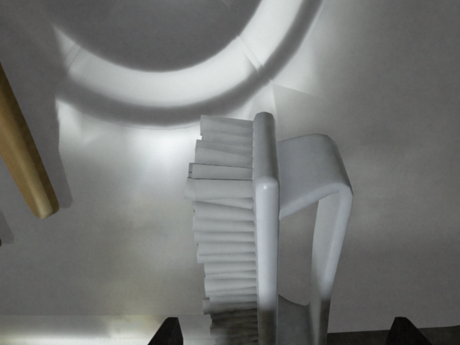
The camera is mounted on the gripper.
To reach the wooden toothbrush seen at column 12, row 151, the hand has to go left.
Looking down the gripper's axis, the fingertips are behind the wooden toothbrush seen at column 12, row 151 by one inch.
